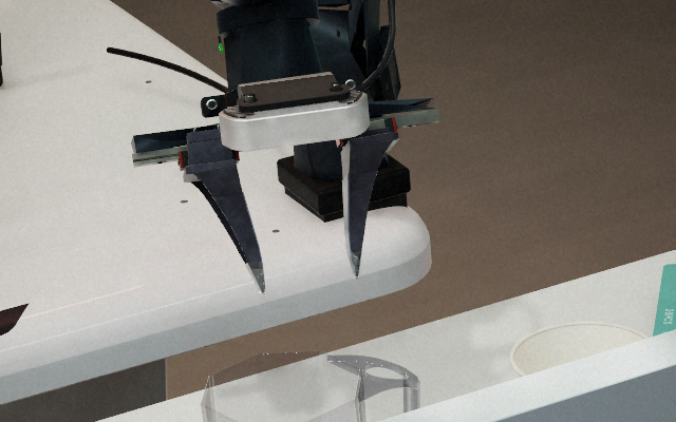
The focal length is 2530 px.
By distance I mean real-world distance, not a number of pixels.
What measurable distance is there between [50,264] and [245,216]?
0.951 ft

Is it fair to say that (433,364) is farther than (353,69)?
No

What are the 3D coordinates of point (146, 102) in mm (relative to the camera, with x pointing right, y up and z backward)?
(-144, 81, -1897)

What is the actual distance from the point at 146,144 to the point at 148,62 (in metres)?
0.602

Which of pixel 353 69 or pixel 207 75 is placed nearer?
pixel 353 69

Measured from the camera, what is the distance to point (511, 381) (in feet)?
2.260

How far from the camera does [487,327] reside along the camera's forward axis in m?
1.499

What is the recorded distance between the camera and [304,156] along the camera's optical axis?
166.6cm

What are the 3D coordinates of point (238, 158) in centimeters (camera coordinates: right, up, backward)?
(-5.5, 2.9, -138.4)

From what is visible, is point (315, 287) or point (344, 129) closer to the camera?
point (344, 129)

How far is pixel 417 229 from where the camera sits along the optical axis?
1.664m

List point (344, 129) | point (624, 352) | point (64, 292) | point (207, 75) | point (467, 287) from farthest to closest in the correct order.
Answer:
1. point (467, 287)
2. point (207, 75)
3. point (64, 292)
4. point (344, 129)
5. point (624, 352)

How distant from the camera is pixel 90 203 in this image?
172.4 centimetres

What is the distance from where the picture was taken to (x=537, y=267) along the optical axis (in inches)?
132.04

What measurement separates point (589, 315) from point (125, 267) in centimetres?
31.0

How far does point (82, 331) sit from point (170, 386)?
1566 mm

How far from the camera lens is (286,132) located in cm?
130.6

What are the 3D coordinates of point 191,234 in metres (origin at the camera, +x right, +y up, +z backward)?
(-0.096, -0.016, -1.659)

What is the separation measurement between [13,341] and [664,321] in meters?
0.401

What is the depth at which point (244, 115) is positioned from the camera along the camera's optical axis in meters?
1.304

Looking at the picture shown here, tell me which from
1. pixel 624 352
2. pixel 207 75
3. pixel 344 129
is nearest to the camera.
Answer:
pixel 624 352

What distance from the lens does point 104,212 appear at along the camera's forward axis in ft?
5.599
